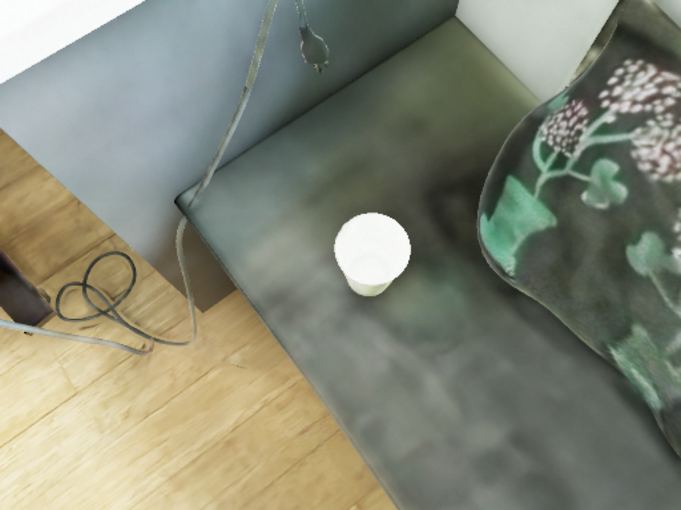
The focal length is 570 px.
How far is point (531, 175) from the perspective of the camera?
2.249ft

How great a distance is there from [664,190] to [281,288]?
1.543ft

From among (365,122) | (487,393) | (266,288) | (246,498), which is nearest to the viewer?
(487,393)

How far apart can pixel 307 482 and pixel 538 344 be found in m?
0.664

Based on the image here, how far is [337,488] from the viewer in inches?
47.26

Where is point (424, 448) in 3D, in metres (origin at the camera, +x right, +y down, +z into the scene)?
(0.105, 0.242, 0.716)

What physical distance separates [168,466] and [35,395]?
0.342m

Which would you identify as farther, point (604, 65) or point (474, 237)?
point (474, 237)

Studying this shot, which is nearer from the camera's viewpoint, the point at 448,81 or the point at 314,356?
the point at 314,356

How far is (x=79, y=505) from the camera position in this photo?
1193mm

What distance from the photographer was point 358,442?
0.726 m

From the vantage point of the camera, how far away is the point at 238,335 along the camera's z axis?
1.302 m

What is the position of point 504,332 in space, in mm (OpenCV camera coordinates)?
(217, 103, 758)

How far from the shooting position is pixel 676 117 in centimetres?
57.3

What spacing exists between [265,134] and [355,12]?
0.716 feet

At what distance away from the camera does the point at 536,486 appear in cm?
69.8

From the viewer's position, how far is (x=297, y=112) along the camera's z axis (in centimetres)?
86.6

